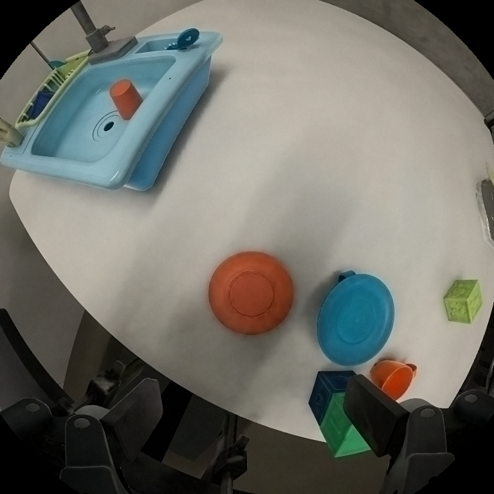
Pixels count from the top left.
- 4.6 centimetres of clearance, enough for the orange plate at (253, 303)? Answer yes or no.
- no
- What is the Euclidean distance between the dark blue block at (321, 392) and the grey toy faucet at (123, 49)?
- 53.4 centimetres
